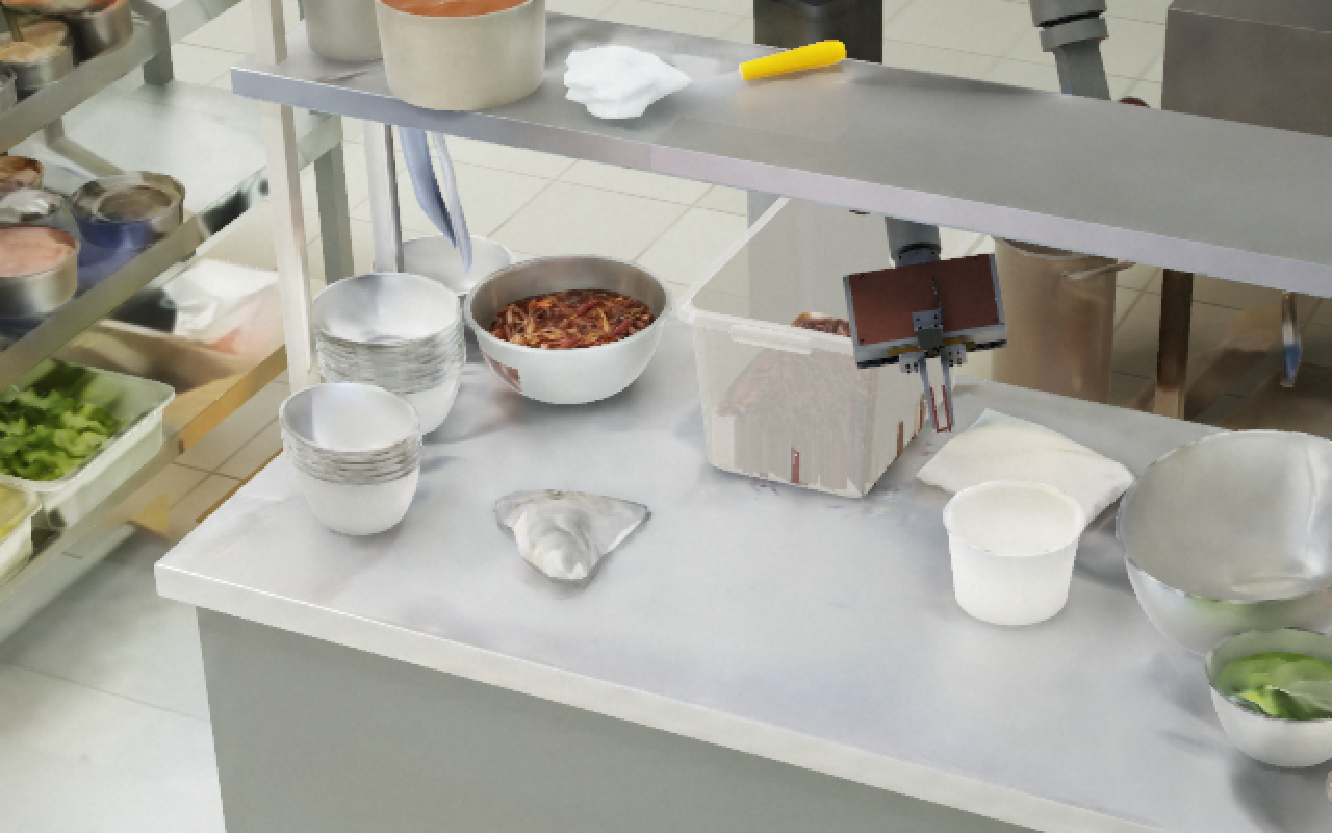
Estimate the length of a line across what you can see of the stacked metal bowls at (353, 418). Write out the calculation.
True size ≈ 14.6 cm
Endpoints: (278, 418), (419, 418)
Size in the image = 419 - 278 = 141 px
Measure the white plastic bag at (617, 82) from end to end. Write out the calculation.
True size ≈ 12.5 cm
Endpoints: (564, 82), (690, 82)
Size in the image = 690 - 564 = 126 px
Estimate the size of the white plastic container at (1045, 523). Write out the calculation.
True size ≈ 12.2 cm
Endpoints: (951, 551), (1076, 551)
Size in the image = 1076 - 951 = 125 px
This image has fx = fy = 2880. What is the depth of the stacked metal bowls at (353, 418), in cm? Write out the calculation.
Distance = focal length · true size / size in the image = 2880 · 14.6 / 141 = 298.2 cm
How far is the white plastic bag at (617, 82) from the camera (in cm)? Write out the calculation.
Distance = focal length · true size / size in the image = 2880 · 12.5 / 126 = 285.7 cm
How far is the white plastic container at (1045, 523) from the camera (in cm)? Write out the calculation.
Distance = focal length · true size / size in the image = 2880 · 12.2 / 125 = 281.1 cm
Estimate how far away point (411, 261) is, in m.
3.467
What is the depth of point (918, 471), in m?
3.108
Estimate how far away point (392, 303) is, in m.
3.241
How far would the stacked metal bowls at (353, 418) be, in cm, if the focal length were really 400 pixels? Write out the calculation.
Distance = focal length · true size / size in the image = 400 · 14.6 / 141 = 41.4 cm
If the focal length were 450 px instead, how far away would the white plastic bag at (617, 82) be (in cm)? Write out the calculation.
Distance = focal length · true size / size in the image = 450 · 12.5 / 126 = 44.6 cm
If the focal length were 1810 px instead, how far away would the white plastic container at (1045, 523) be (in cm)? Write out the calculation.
Distance = focal length · true size / size in the image = 1810 · 12.2 / 125 = 176.7 cm
